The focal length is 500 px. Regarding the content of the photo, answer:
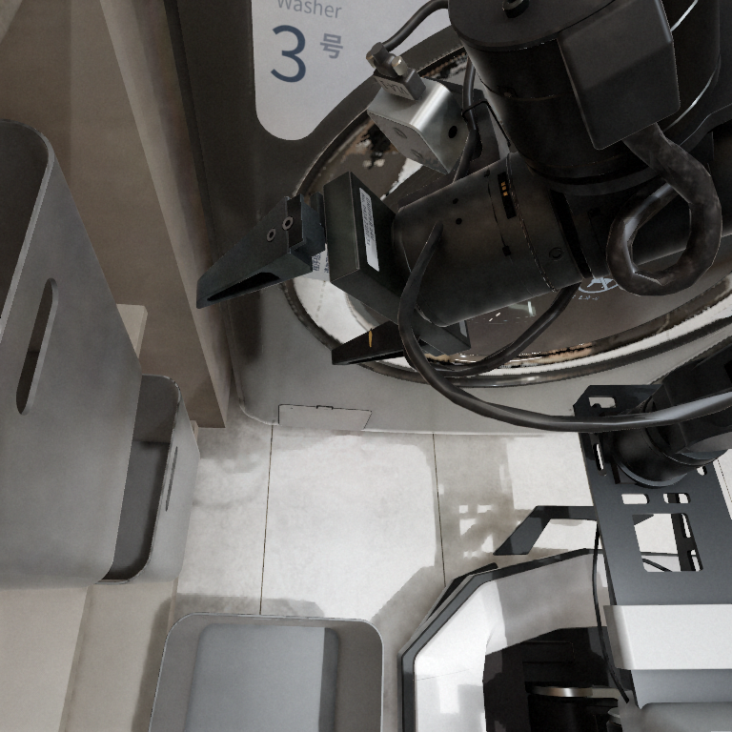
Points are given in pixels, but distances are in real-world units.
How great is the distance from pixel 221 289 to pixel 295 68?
194 mm

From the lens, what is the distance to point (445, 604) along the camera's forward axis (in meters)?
0.699

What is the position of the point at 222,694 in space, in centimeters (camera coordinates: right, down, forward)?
(-22.4, 51.2, 77.6)

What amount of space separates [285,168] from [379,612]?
0.771 meters

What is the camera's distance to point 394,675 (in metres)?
0.842

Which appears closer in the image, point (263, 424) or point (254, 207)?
point (254, 207)

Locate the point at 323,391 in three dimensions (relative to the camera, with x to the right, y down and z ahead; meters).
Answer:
(-0.069, 0.041, 0.807)

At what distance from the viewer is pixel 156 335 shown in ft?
2.088

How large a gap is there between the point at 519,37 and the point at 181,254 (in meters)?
0.472

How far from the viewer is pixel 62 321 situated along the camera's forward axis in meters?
0.304

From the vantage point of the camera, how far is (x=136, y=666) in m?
0.756

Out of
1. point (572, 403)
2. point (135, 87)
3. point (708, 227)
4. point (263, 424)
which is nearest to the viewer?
point (708, 227)

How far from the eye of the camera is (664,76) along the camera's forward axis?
106 mm

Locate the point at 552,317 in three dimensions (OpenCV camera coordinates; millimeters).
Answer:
(90, -23, 239)

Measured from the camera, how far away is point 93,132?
1.194 feet

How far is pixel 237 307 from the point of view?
1.981ft

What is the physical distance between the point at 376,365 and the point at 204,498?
0.434 meters

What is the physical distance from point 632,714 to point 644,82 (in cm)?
54.9

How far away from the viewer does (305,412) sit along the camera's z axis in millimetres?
894

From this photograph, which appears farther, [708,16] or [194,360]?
[194,360]

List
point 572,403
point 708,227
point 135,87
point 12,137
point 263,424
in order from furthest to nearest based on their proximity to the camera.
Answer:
1. point 263,424
2. point 572,403
3. point 135,87
4. point 12,137
5. point 708,227

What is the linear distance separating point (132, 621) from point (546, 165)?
2.910 feet

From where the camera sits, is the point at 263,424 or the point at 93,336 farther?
the point at 263,424
